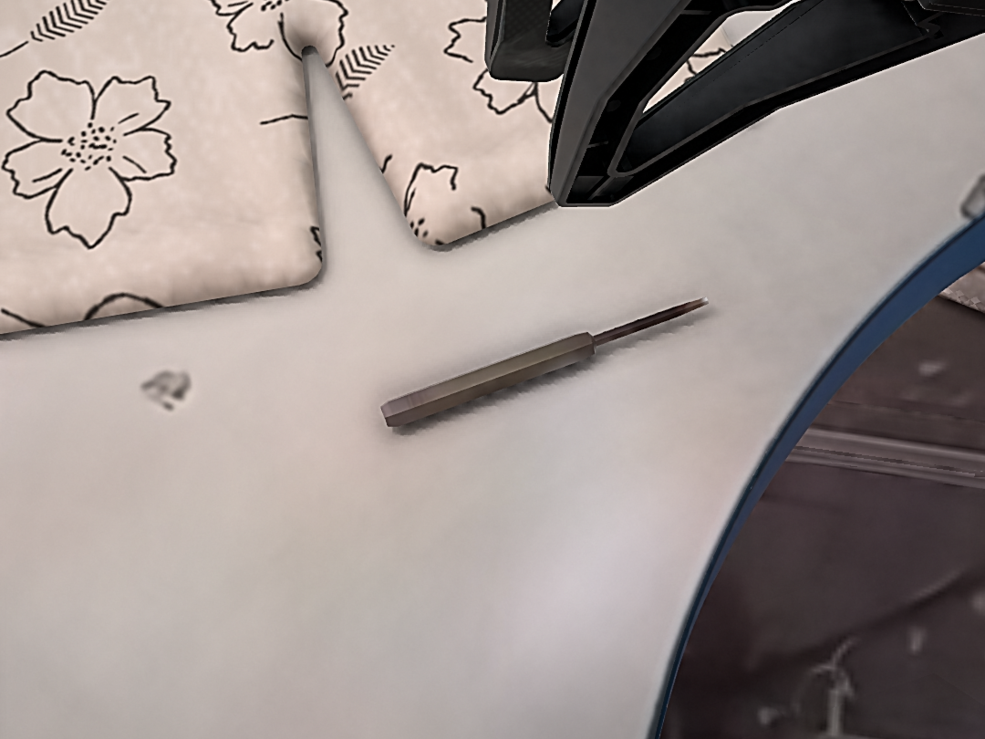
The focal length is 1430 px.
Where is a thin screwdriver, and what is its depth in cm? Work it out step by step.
Location: (435, 403)
Endpoints: (384, 416), (707, 301)
Size in the image = √((707 − 384)² + (416 − 301)²) = 343 px
Physical size ≈ 7.8 cm
Depth = focal length × physical size / size in the image = 1430 × 7.8 / 343 = 32.5 cm
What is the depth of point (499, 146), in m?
0.34
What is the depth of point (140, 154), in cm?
33.9
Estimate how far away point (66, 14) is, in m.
0.36
